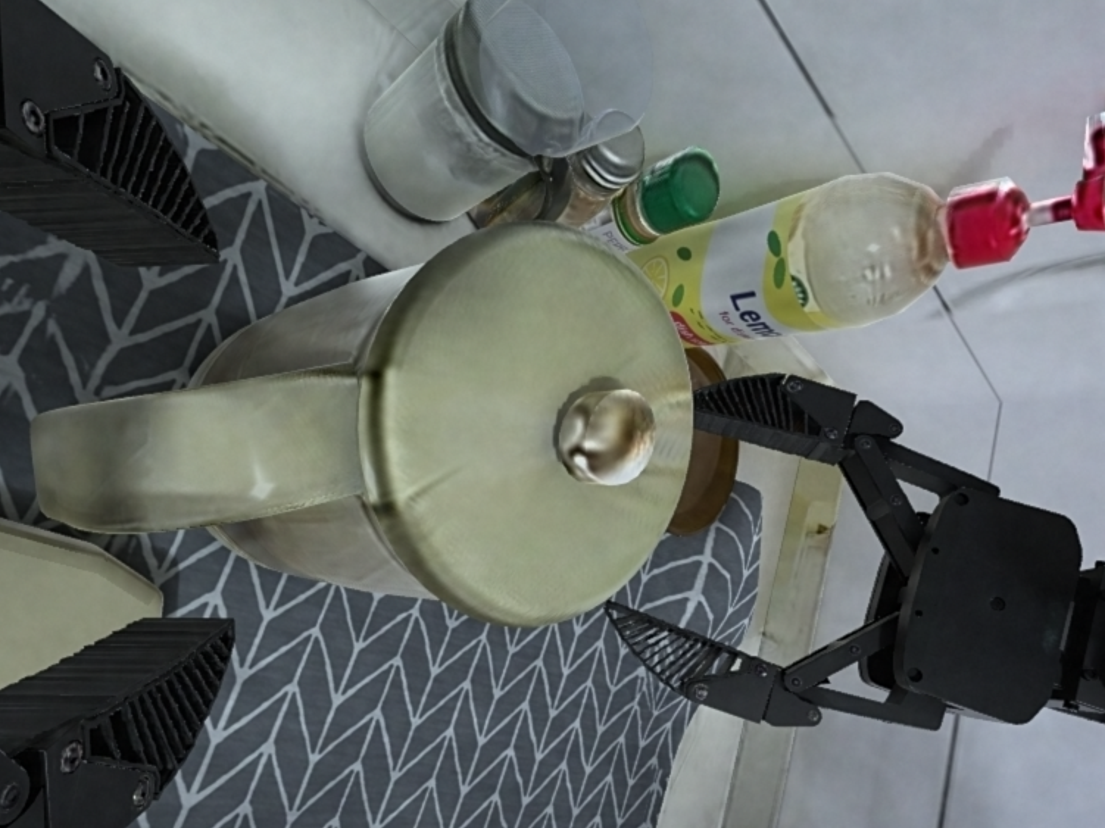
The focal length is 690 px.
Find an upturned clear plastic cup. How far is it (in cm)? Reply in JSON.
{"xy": [576, 46], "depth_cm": 27.3}
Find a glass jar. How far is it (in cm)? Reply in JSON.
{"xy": [443, 122], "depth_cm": 31.3}
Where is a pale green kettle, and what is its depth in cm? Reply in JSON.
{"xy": [552, 465], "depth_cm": 20.9}
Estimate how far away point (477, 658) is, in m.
0.422
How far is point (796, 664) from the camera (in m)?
0.292
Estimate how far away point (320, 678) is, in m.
0.354
